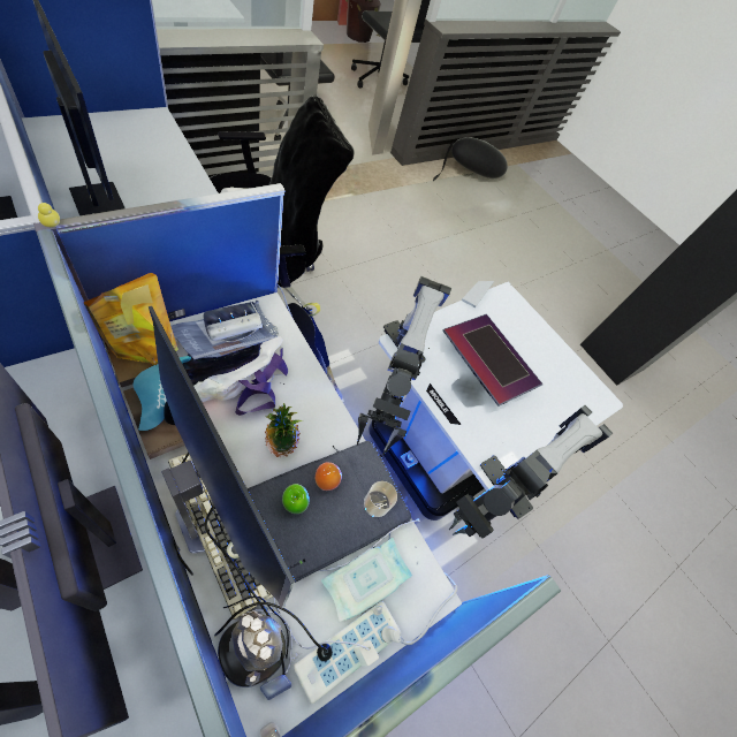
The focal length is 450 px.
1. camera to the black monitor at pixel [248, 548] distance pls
about 0.8 metres
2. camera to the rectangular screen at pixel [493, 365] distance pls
about 1.7 metres
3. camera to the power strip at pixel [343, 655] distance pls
about 1.1 metres
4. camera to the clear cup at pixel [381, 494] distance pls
about 1.3 metres
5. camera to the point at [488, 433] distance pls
about 1.6 metres
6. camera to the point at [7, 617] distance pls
about 1.0 metres
